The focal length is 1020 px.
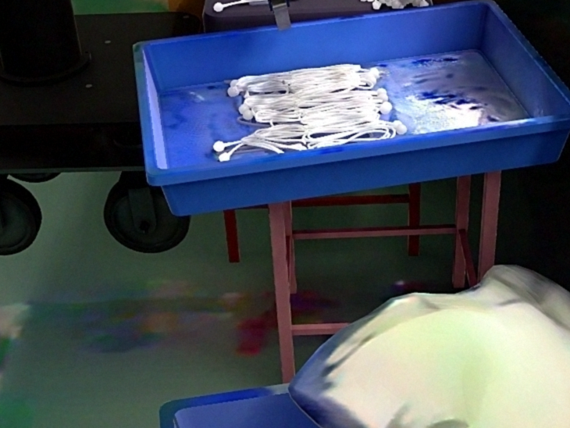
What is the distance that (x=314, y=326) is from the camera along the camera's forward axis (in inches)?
68.52

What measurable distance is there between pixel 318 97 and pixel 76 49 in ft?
2.097

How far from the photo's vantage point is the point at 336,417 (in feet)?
3.391

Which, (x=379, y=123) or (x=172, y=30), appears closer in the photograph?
(x=379, y=123)

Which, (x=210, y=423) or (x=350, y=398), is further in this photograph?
(x=210, y=423)

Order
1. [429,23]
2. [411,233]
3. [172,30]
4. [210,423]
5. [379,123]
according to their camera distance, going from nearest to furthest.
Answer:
[210,423] < [379,123] < [429,23] < [411,233] < [172,30]

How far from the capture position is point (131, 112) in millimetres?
1892

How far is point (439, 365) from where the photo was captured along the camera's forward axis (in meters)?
1.069

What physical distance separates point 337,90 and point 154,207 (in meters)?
0.580

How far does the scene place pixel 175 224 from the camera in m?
2.102

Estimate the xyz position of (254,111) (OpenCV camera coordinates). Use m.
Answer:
(-0.049, -0.162, 1.604)

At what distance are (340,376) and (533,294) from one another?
0.312 m

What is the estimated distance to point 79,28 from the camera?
7.261ft

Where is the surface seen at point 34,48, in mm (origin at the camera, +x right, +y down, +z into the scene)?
(-484, -321, 1971)

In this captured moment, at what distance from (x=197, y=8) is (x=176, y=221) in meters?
0.510

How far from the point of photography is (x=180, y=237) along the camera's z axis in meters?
2.112

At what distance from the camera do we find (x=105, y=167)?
1.924 metres

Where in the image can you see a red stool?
(280, 226)
